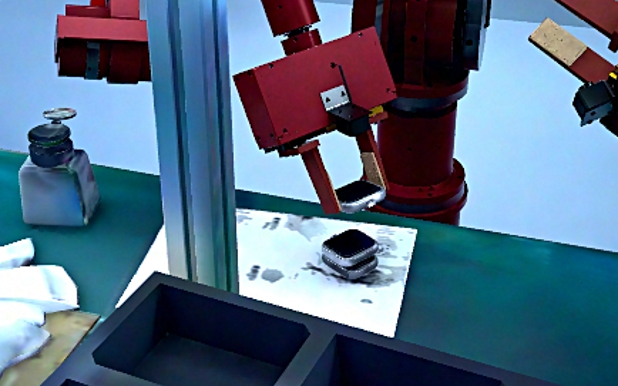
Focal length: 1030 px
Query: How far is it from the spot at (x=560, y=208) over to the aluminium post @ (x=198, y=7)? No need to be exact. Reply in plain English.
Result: That's roughly 207cm.
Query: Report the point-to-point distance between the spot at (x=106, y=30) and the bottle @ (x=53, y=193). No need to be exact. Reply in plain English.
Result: They're about 19cm apart.
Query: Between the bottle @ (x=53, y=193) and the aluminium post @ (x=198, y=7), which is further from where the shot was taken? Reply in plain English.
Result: The bottle lies farther out.
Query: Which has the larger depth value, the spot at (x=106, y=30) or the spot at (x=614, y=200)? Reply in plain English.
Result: The spot at (x=614, y=200), I'd say.
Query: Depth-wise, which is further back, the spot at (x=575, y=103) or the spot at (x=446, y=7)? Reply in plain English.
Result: That's the spot at (x=446, y=7).
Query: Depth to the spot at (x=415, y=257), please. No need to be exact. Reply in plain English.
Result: Its depth is about 107cm.
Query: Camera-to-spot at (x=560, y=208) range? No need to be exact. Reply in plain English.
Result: About 261cm from the camera.
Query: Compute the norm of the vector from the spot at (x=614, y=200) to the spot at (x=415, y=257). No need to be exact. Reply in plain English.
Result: Looks like 172cm.
